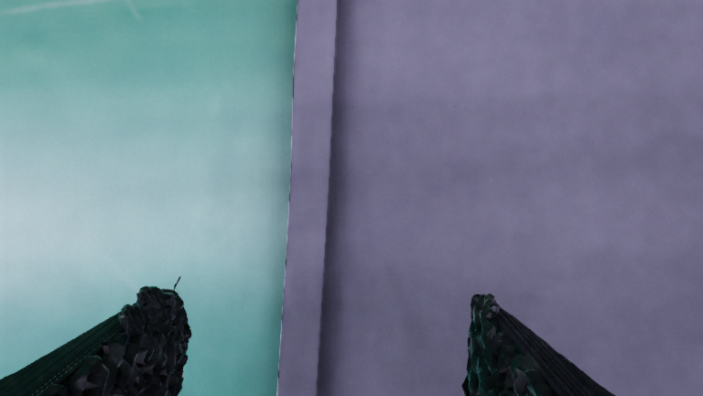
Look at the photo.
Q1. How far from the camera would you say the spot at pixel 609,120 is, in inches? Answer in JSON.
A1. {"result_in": 6.5}

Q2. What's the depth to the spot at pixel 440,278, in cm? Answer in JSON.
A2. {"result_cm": 16.4}

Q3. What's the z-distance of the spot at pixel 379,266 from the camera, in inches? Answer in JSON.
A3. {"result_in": 6.5}

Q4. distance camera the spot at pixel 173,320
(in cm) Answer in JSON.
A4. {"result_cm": 9.5}

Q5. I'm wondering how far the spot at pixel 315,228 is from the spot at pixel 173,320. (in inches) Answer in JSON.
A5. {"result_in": 2.6}

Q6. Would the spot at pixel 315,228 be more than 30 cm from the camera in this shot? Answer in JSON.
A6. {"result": false}

